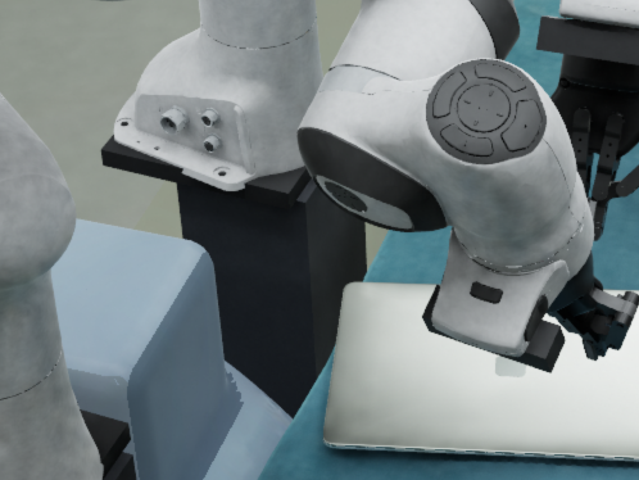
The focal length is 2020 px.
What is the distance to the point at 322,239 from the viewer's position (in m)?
2.013

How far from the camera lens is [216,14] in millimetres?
1867

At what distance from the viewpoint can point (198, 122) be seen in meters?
1.948

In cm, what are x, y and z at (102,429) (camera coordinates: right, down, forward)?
(-18.2, 15.8, 169.0)

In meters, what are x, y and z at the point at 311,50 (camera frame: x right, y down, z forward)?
(-0.008, -0.179, 1.911)

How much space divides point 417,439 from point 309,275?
370 mm

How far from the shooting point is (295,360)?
208.7cm

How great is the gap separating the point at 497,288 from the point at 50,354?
40.1 centimetres

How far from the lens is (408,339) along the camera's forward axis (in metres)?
1.765

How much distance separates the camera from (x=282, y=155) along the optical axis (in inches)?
76.47

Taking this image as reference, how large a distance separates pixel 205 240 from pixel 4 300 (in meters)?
0.592

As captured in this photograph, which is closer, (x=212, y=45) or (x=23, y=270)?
(x=23, y=270)

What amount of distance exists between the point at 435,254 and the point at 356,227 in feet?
0.790

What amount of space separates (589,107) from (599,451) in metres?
0.288

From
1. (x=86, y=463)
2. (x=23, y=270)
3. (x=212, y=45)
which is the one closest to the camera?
(x=23, y=270)

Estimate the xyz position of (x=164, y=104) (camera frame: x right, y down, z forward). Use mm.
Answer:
(-150, -131, 1959)

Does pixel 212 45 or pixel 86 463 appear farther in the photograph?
pixel 212 45

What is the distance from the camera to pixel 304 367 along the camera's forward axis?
2089mm

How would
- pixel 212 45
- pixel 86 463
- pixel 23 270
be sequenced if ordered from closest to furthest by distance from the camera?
1. pixel 23 270
2. pixel 86 463
3. pixel 212 45

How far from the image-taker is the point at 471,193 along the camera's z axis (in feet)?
3.985

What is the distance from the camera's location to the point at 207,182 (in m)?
1.951

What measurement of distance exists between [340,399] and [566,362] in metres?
0.197
